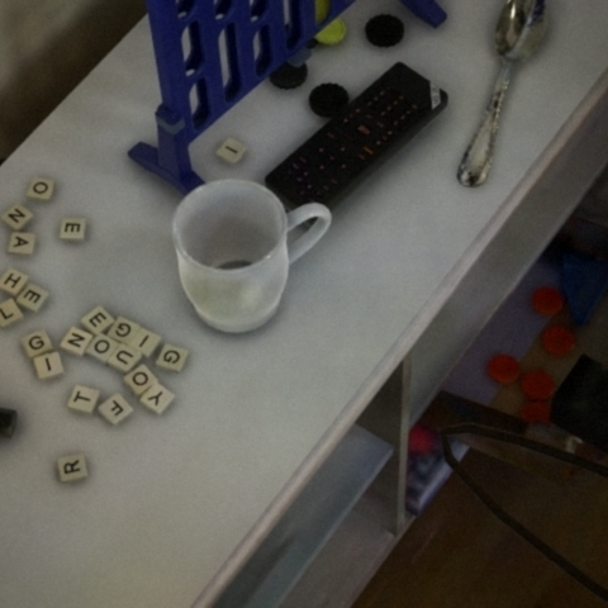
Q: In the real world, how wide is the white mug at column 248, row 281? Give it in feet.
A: 0.3 ft
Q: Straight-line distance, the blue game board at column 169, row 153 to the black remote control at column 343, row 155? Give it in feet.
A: 0.4 ft
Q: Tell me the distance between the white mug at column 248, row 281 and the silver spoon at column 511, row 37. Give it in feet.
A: 1.2 ft
